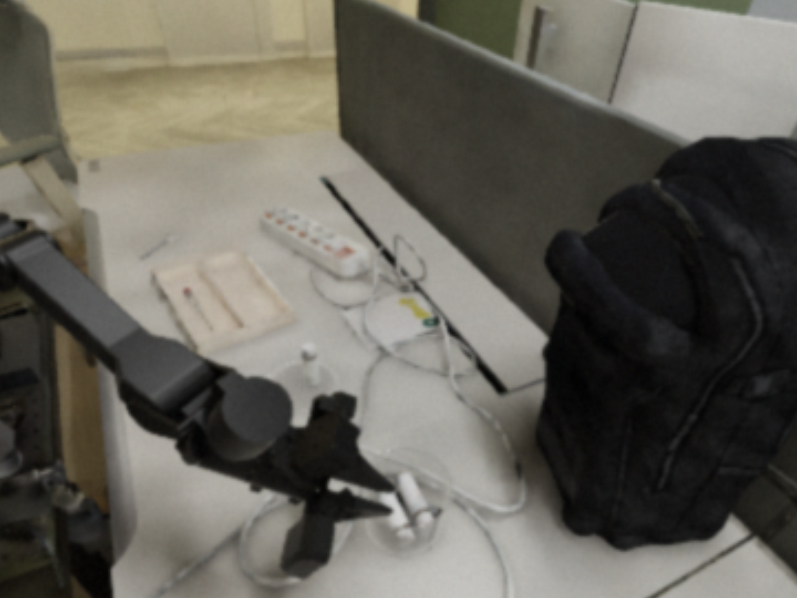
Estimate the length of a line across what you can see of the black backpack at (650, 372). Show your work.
Actual size ≈ 48.8 cm
Edge pixels: (566, 527), (780, 137)
Size in the image = √((780 − 566)² + (527 − 137)²) = 445 px
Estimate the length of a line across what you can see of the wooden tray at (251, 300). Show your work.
Actual size ≈ 19.1 cm
Edge pixels: (173, 312), (267, 278)
Size in the image = √((267 − 173)² + (312 − 278)²) = 100 px
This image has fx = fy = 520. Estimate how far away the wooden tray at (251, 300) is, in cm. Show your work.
Depth = focal length × actual size / size in the image = 520 × 19.1 / 100 = 99.3 cm
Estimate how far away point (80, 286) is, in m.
0.475
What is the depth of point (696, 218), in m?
0.477
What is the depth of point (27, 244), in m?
0.467
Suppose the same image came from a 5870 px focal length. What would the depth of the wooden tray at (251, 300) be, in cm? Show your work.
Depth = focal length × actual size / size in the image = 5870 × 19.1 / 100 = 1121.2 cm
